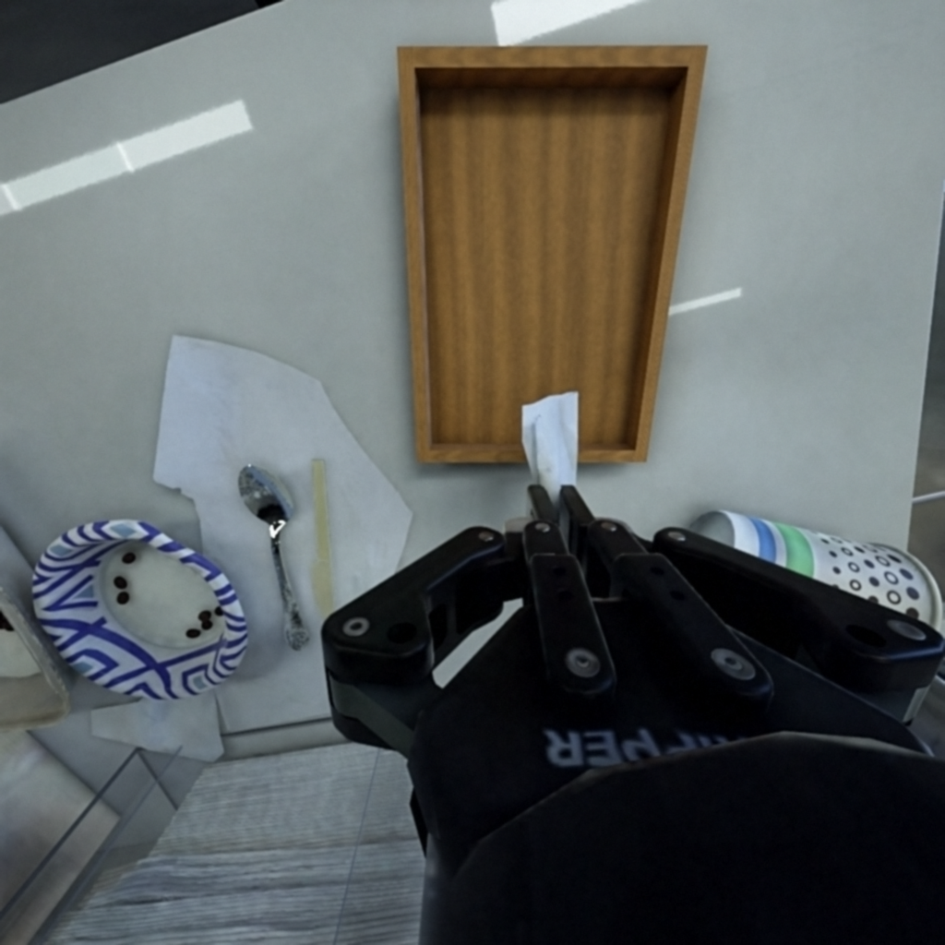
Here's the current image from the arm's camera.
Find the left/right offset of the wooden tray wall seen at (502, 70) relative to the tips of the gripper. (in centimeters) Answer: 1.9 centimeters left, approximately.
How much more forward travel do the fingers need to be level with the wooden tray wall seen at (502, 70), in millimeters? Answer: About 94 millimeters, forward only.
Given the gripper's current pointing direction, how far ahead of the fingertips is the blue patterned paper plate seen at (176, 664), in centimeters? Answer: 8.9 centimeters more.
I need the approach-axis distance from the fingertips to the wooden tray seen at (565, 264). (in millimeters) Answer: Roughly 107 millimeters.
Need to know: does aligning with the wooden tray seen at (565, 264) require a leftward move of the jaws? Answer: No
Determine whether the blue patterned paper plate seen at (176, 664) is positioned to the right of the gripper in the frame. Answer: No
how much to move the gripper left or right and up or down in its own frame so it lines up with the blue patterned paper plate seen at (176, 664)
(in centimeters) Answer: Shift 27.5 centimeters left and 18.3 centimeters down.
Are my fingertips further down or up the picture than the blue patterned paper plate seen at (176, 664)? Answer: In the picture, the fingertips appear further up.
